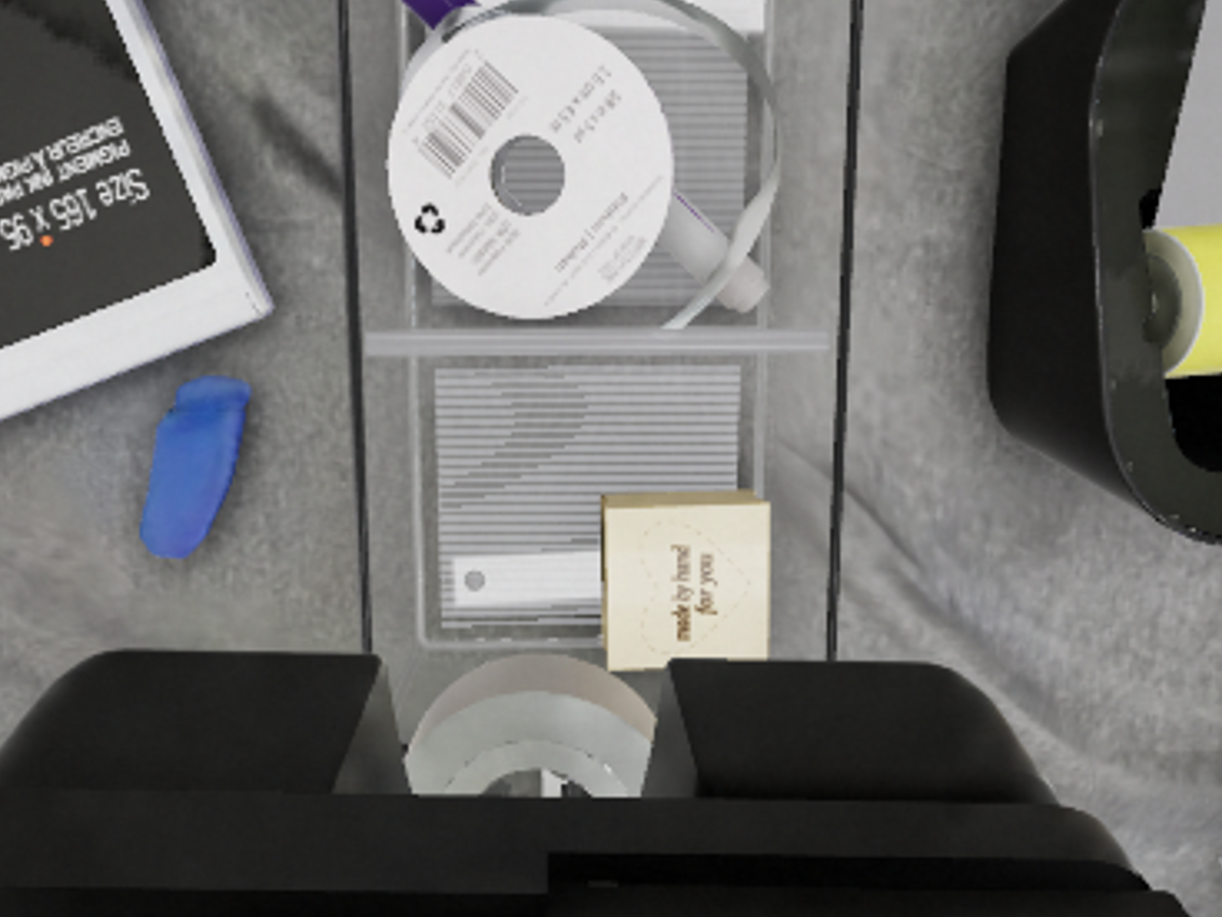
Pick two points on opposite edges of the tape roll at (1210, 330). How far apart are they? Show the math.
Actual size ≈ 3.9 cm
Edge pixels: (1210, 223), (1210, 375)
Apparent size = 375 − 223 = 152 px
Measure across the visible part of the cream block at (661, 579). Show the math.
Actual size ≈ 5.1 cm
Edge pixels: (601, 579), (770, 579)
Apparent size = 770 − 601 = 169 px
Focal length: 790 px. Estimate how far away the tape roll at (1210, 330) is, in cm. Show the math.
Depth = focal length × actual size / apparent size = 790 × 3.9 / 152 = 20.3 cm
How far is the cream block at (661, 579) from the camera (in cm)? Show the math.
Depth = focal length × actual size / apparent size = 790 × 5.1 / 169 = 23.8 cm
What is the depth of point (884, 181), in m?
0.25
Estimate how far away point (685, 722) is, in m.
0.04
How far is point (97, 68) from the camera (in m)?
0.23
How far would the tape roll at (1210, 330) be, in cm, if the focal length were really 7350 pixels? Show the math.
Depth = focal length × actual size / apparent size = 7350 × 3.9 / 152 = 188.6 cm
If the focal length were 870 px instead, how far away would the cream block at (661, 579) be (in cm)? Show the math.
Depth = focal length × actual size / apparent size = 870 × 5.1 / 169 = 26.3 cm
